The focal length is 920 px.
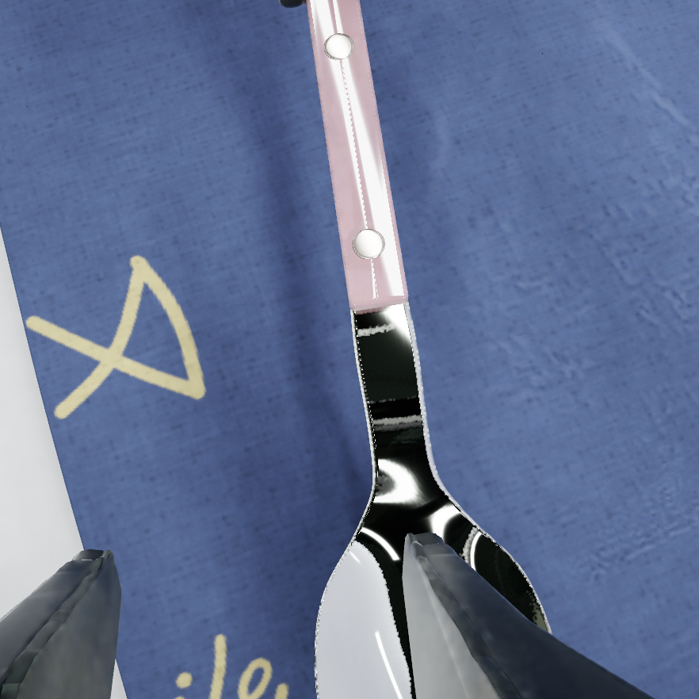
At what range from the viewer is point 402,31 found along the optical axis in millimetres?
302

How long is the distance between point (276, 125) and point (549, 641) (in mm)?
223

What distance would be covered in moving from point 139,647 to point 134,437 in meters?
0.057

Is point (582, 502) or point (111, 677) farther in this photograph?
point (582, 502)

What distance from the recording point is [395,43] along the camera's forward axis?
301 mm

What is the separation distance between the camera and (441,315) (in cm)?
27.4

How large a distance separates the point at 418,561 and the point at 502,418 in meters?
0.140

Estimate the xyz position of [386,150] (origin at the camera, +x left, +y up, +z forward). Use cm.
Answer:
(-1.2, 6.3, 29.0)

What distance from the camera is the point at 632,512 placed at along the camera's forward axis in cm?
25.8

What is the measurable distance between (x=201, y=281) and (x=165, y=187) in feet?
0.113

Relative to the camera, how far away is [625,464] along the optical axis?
26.2 cm

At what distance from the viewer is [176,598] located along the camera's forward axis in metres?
0.251

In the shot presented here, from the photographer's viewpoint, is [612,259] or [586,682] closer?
[586,682]

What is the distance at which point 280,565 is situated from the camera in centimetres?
25.4

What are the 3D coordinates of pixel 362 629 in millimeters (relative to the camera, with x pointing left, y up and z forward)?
(-2, -52, 173)

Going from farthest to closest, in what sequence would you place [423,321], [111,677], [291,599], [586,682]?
[423,321]
[291,599]
[111,677]
[586,682]

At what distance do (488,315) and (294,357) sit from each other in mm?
59

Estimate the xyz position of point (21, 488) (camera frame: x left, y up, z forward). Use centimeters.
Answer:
(9.3, -3.9, 26.1)

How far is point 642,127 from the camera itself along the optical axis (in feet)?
0.959

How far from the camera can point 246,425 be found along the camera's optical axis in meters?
0.264

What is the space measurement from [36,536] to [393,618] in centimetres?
12.6

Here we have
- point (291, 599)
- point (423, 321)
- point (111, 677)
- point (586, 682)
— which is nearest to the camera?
point (586, 682)

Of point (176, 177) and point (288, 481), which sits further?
point (176, 177)
